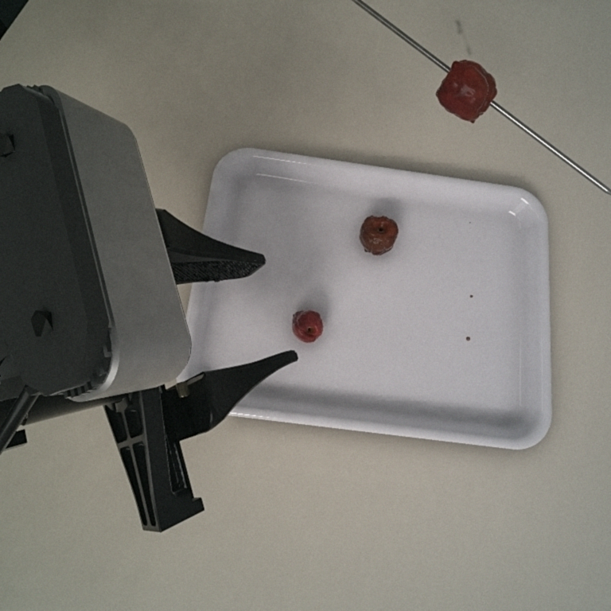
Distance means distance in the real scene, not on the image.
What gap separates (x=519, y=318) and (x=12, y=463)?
360 mm

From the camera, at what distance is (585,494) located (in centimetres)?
28.1

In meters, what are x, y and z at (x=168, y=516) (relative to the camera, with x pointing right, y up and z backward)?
(-0.053, -0.082, -0.157)

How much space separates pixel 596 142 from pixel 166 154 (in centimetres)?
35.7

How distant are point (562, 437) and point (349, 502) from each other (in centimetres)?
15.8

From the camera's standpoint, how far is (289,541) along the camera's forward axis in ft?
0.858

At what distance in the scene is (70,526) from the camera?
0.254 meters

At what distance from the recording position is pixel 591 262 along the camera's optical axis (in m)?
0.320

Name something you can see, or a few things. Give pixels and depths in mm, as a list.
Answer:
- dark red date (380, 241): 284 mm
- metal skewer (545, 143): 192 mm

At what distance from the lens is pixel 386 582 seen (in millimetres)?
260

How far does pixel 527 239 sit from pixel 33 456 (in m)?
0.378

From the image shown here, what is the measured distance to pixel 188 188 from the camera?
310 mm

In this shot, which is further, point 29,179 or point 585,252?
point 585,252

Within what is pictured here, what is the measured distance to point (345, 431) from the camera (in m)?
0.279

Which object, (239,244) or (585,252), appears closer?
(239,244)

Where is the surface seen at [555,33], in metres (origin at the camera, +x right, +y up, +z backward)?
(0.227, 0.246, -0.369)

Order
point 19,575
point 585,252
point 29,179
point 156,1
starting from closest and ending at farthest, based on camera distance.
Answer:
point 29,179 < point 19,575 < point 585,252 < point 156,1

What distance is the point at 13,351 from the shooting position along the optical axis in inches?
3.71
